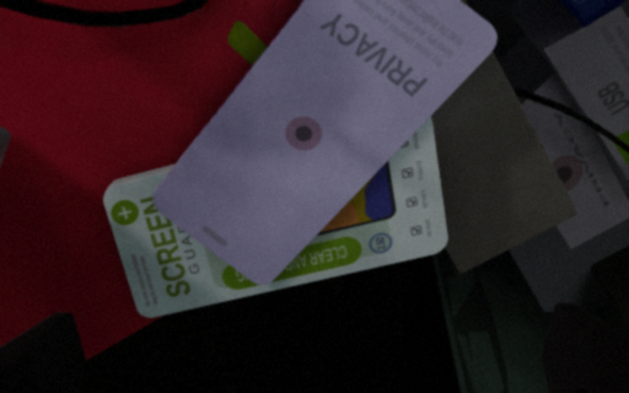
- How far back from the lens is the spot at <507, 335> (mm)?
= 1120
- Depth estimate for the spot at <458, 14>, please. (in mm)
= 214
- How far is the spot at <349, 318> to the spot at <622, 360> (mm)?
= 1712
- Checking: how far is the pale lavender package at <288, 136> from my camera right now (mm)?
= 242
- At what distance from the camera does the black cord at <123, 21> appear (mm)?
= 175
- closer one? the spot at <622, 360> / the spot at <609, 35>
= spot at <622, 360>
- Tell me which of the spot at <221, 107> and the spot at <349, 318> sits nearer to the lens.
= spot at <221, 107>
